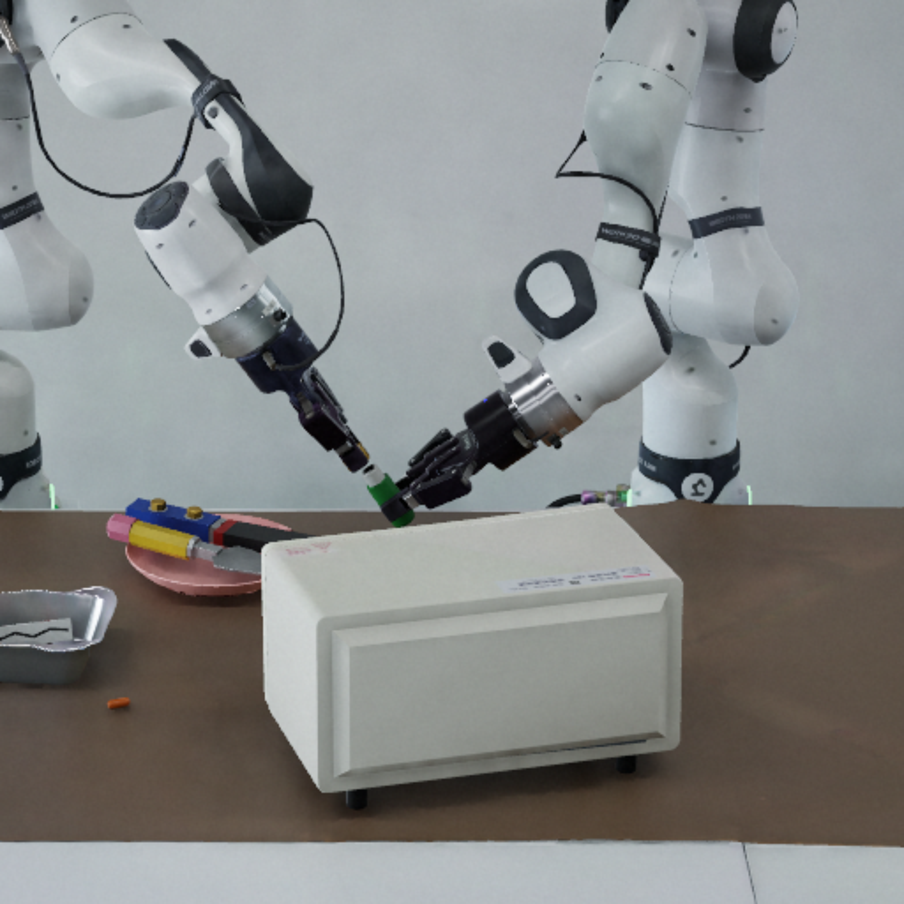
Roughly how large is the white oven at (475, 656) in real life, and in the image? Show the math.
Actual span ≈ 40.6 cm
Edge pixels: (264, 682), (681, 632)
Apparent span = sqrt((681 - 264)^2 + (682 - 632)^2) = 420 px
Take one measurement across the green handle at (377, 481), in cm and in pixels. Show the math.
Actual span ≈ 4.2 cm
Edge pixels: (367, 467), (390, 499)
Apparent span = sqrt((390 - 367)^2 + (499 - 467)^2) = 39 px
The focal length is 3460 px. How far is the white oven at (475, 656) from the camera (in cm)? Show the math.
Distance = focal length * actual span / apparent span = 3460 * 40.6 / 420 = 334.5 cm
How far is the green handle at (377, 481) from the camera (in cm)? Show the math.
Distance = focal length * actual span / apparent span = 3460 * 4.2 / 39 = 372.6 cm
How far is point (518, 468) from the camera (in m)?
4.592
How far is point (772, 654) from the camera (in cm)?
360.2
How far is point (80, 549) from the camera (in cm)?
384.6
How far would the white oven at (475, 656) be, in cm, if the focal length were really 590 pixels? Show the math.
Distance = focal length * actual span / apparent span = 590 * 40.6 / 420 = 57.0 cm
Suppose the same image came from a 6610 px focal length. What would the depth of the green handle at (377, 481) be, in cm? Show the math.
Distance = focal length * actual span / apparent span = 6610 * 4.2 / 39 = 711.8 cm
